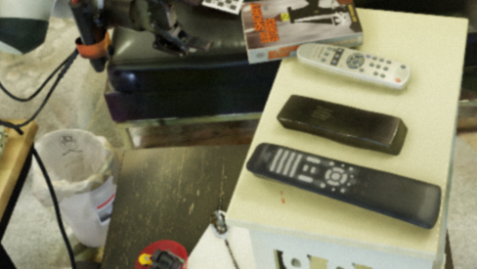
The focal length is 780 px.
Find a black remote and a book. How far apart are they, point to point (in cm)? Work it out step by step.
Black remote: pixel (378, 191), depth ≈ 93.0 cm
Book: pixel (325, 22), depth ≈ 115.7 cm
Offset across the image ≈ 21.8 cm
Depth offset = 115.7 - 93.0 = 22.7 cm
Distance = √(offset across the image² + depth offset²) = √(21.8² + 22.7²) = 31.5 cm
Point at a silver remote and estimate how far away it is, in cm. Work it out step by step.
Location: (401, 74)
Edges: (297, 53), (411, 77)
Size in the image = √((411 - 297)² + (77 - 53)²) = 116 px
True size ≈ 16.5 cm
Distance = focal length × true size / size in the image = 780 × 16.5 / 116 = 110.9 cm
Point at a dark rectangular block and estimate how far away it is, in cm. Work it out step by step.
Location: (359, 130)
Edges: (279, 110), (405, 138)
Size in the image = √((405 - 279)² + (138 - 110)²) = 129 px
True size ≈ 17.1 cm
Distance = focal length × true size / size in the image = 780 × 17.1 / 129 = 103.4 cm
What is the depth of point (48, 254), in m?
2.320
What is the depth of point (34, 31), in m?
1.153
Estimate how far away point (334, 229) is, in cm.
92.8
